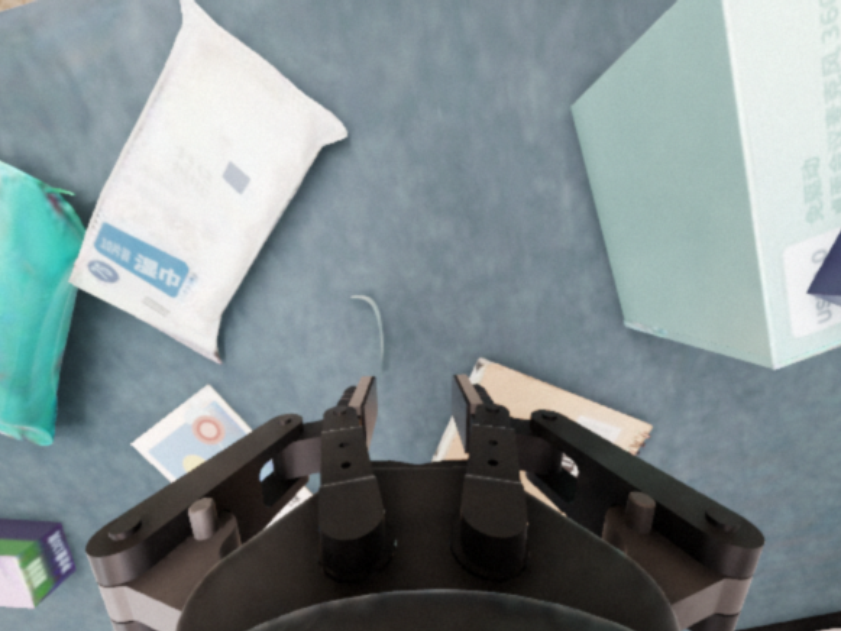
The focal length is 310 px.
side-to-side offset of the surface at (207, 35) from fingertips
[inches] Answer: I'd say 4.6 inches left.
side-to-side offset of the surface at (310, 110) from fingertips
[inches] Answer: I'd say 2.5 inches left.
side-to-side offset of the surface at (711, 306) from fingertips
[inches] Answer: I'd say 6.1 inches right.
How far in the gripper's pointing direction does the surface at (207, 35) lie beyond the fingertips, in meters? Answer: That'd be 0.074 meters.
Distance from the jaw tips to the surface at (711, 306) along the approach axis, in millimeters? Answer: 19 millimeters ahead.
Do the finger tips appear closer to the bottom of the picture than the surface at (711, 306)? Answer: Yes.
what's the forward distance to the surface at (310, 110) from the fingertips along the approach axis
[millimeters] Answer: Still 83 millimeters.
